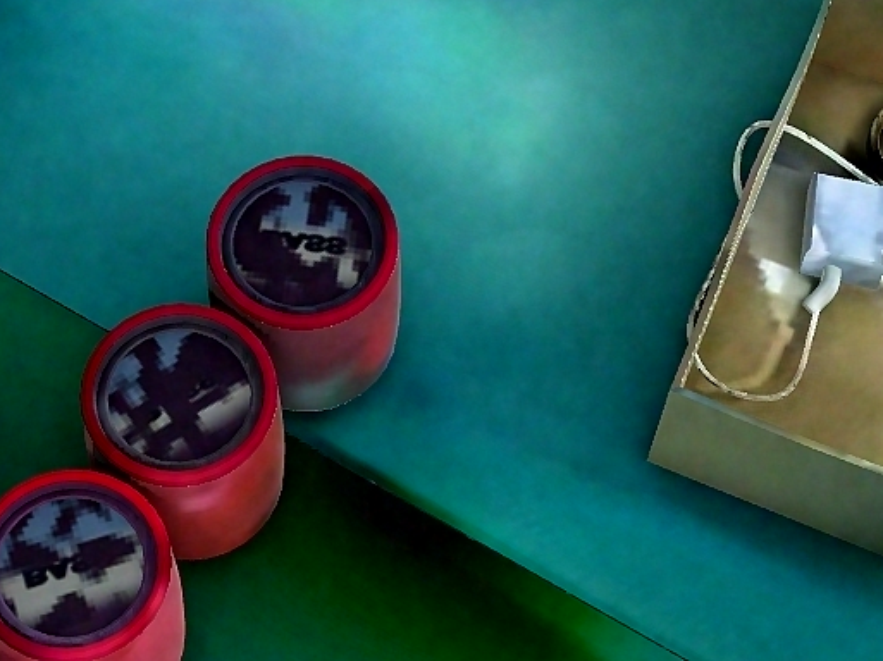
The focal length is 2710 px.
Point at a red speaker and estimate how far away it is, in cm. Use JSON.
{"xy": [160, 396], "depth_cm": 102.4}
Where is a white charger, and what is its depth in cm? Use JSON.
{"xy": [854, 241], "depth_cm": 111.3}
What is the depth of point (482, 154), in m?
1.16
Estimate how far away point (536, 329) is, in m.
1.13
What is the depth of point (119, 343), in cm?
103.5
